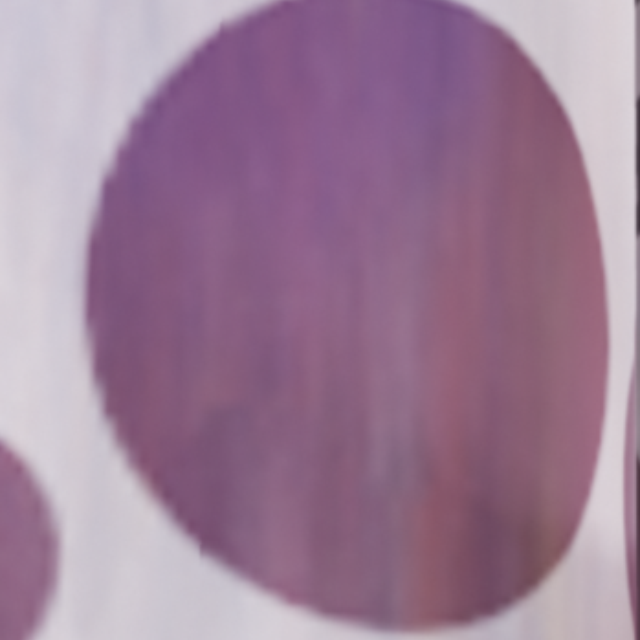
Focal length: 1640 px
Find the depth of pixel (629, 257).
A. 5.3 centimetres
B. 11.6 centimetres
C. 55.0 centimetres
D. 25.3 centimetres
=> B. 11.6 centimetres
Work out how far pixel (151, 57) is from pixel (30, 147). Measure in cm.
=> 0.9 centimetres
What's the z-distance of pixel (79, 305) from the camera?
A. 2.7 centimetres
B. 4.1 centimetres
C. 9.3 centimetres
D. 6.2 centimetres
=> C. 9.3 centimetres
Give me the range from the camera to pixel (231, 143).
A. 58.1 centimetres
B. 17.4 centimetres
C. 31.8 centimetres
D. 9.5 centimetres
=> D. 9.5 centimetres
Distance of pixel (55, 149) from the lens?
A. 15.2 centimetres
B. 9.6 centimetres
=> B. 9.6 centimetres
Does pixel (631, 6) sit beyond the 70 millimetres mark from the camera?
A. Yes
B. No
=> A. Yes
